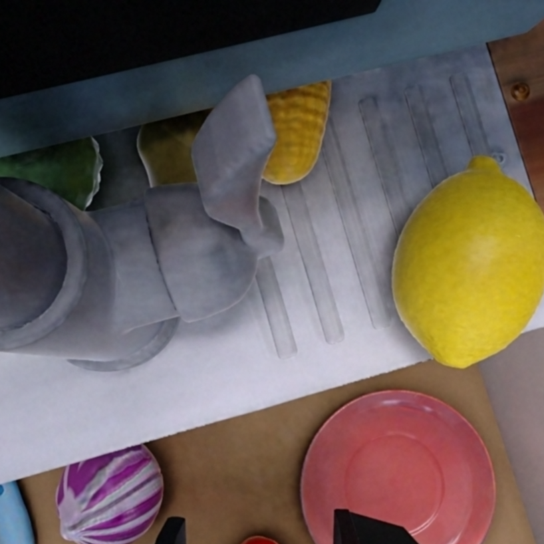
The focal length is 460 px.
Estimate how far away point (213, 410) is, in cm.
16.1
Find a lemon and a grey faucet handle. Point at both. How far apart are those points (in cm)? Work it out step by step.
Lemon: at (480, 227), depth: about 12.4 cm
Grey faucet handle: at (200, 229), depth: about 10.5 cm
Gap in the image plane: about 7.3 cm
Depth gap = 12.4 - 10.5 = 1.9 cm
Total distance = sqrt(gap in the image plane^2 + depth gap^2) = sqrt(7.3^2 + 1.9^2) = 7.5 cm
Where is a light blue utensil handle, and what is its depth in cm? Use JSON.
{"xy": [5, 497], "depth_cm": 24.0}
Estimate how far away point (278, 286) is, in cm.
16.4
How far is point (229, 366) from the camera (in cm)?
16.2
